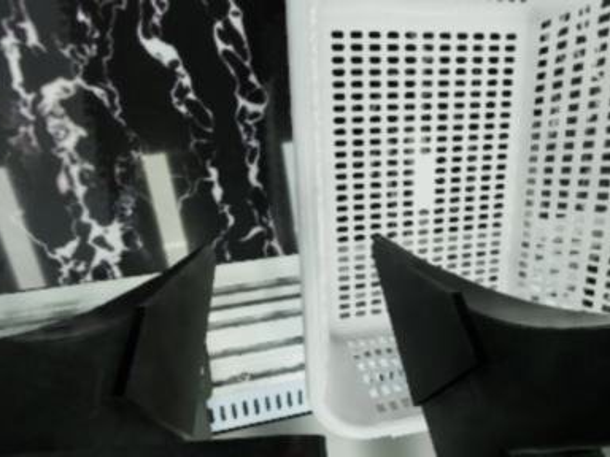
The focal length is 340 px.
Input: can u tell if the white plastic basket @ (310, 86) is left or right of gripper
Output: right
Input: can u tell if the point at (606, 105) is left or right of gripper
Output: right
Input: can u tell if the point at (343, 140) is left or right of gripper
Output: right
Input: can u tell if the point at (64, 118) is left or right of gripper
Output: left
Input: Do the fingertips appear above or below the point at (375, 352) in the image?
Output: above
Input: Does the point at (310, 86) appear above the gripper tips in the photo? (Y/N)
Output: Y
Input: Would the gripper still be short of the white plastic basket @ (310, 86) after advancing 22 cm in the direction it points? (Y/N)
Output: N
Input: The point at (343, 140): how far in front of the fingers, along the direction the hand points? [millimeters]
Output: 159
